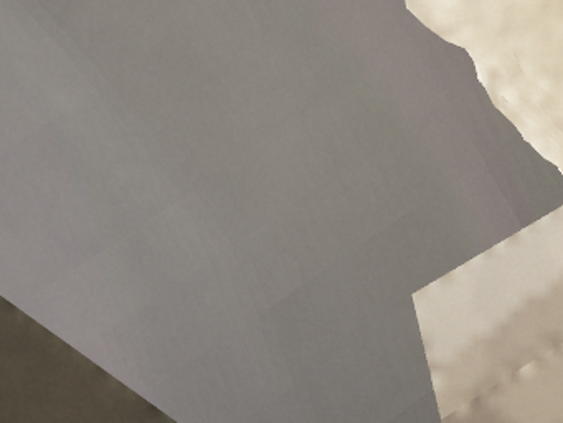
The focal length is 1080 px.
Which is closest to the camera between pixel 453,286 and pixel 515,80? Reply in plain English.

Weighing pixel 453,286 against pixel 515,80 for camera distance, the nearer is pixel 515,80.

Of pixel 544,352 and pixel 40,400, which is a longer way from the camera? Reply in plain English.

In this photo, of pixel 544,352 and pixel 40,400, the more distant one is pixel 544,352.

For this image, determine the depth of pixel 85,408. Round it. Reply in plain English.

The camera sees pixel 85,408 at a depth of 17 inches.

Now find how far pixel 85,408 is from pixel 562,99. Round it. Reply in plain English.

The estimated distance from pixel 85,408 to pixel 562,99 is 9 inches.

